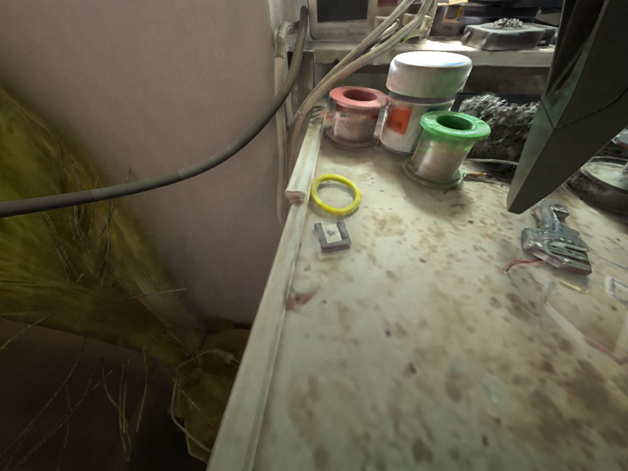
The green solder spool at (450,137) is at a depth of 8.7 centimetres.
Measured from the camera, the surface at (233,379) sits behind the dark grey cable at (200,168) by 30.7 centimetres.
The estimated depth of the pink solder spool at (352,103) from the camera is 11.1 centimetres.
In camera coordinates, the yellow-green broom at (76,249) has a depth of 20.0 centimetres.
